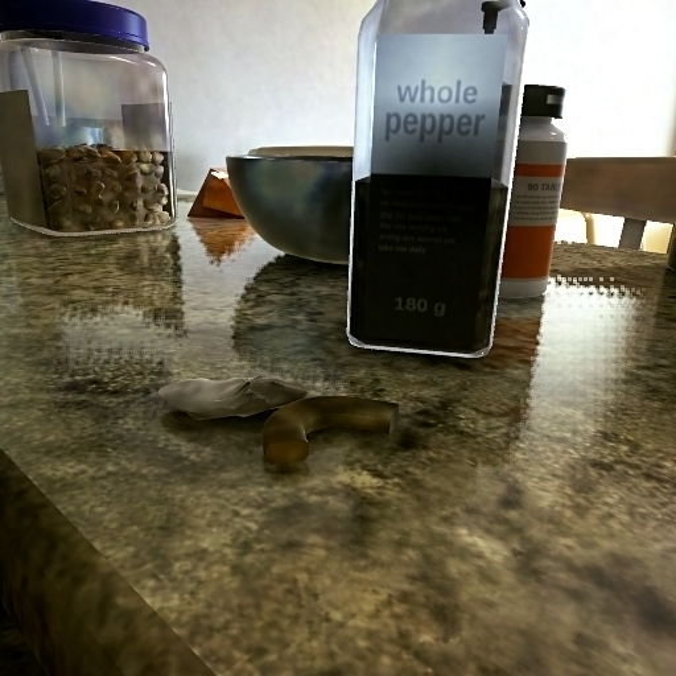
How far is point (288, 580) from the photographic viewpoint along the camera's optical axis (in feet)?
0.336

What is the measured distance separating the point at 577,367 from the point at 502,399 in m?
0.047

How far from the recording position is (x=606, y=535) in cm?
11.7

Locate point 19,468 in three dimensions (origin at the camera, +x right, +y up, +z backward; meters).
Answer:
(-0.076, -0.031, -0.134)

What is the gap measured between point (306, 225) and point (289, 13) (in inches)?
34.48

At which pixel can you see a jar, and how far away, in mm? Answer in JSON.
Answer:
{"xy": [112, 165], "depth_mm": 447}

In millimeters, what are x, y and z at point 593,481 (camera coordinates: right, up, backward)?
(62, -35, -136)

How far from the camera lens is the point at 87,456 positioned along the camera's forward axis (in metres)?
0.140

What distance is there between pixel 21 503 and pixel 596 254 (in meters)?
0.435

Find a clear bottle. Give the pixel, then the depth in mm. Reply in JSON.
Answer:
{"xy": [469, 97], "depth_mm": 181}

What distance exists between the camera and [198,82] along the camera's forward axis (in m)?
0.930

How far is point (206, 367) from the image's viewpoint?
0.649ft

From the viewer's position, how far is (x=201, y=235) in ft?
1.561

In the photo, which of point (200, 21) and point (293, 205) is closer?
point (293, 205)

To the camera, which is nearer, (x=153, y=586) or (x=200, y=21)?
(x=153, y=586)

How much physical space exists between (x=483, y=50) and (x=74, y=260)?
0.946ft

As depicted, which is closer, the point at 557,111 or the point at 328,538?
the point at 328,538

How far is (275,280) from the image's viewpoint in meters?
0.327

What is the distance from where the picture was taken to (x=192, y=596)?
0.098 metres
